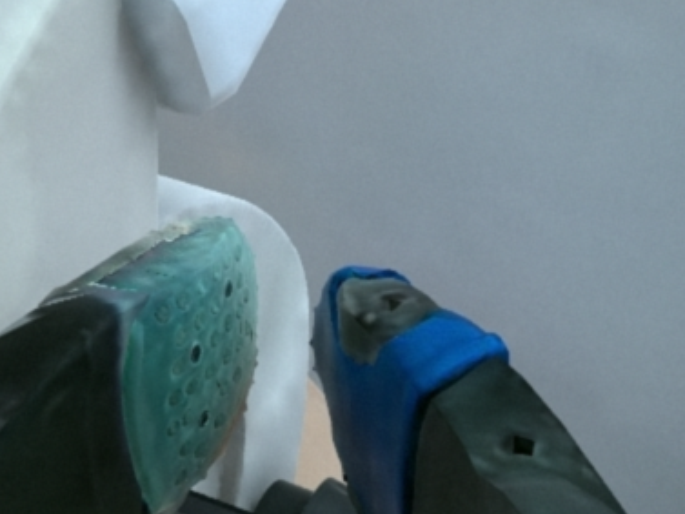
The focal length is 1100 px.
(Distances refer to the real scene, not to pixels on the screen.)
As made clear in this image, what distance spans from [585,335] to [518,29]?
0.346 meters

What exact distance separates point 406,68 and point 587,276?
0.950 ft

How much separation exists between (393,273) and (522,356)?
1.142 meters

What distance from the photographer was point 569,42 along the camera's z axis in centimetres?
103.2

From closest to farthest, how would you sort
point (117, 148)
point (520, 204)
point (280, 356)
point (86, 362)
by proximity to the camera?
point (86, 362), point (117, 148), point (280, 356), point (520, 204)

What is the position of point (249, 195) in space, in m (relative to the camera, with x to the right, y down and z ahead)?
(-0.104, -0.069, 1.235)

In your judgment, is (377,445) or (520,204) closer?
(377,445)

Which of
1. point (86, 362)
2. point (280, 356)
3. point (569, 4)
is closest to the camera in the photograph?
point (86, 362)

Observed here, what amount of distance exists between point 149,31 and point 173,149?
1.083m

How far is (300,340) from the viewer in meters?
0.347

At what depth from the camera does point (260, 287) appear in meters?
0.298

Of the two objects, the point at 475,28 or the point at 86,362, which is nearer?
the point at 86,362

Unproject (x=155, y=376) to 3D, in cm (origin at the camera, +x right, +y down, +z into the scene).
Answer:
(-1.6, 1.0, 9.7)

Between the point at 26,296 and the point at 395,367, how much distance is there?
8.9cm

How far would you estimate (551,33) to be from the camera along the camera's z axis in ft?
3.389

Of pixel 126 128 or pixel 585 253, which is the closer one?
pixel 126 128

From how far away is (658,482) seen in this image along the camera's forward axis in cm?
125.2

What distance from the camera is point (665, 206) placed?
1.082 meters

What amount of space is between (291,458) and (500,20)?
746 millimetres

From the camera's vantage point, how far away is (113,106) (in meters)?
0.173

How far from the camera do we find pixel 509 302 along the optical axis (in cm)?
119.6

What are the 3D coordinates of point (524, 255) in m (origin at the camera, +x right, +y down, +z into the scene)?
(0.192, -0.002, 1.161)

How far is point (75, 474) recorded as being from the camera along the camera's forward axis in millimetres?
93
